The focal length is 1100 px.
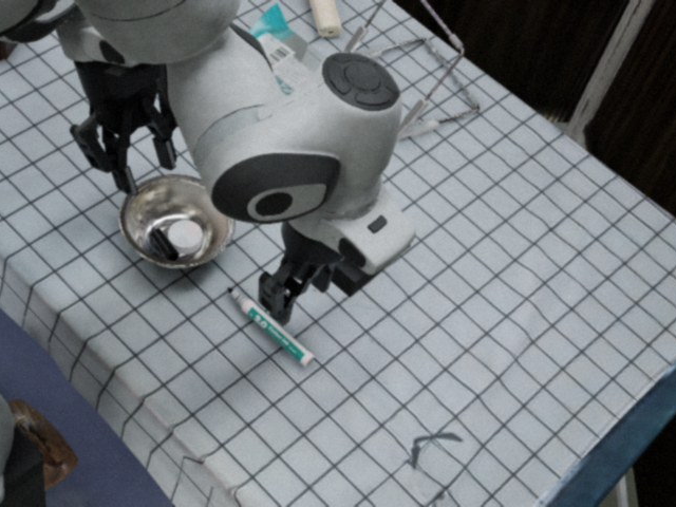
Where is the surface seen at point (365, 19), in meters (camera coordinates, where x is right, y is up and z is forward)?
(0.041, 0.341, 1.598)

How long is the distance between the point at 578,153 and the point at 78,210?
683 mm

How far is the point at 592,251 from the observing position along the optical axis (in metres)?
1.424

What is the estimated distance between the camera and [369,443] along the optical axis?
1205mm

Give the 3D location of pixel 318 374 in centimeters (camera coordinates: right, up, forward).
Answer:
(-2.2, -13.7, 124.1)

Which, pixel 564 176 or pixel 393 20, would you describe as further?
pixel 393 20

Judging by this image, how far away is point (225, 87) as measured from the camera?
0.919m

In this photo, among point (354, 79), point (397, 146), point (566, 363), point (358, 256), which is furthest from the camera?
point (397, 146)

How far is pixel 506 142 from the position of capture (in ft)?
4.952

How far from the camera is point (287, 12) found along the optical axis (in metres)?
1.578

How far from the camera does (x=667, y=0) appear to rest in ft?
6.319

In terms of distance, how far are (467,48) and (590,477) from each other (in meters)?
1.132

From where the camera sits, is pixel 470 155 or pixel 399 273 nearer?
pixel 399 273

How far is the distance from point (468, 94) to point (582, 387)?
0.461 meters

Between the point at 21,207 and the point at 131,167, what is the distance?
5.73 inches

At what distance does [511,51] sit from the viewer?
2.170 meters

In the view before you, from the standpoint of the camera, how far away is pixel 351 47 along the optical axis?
1.505 meters

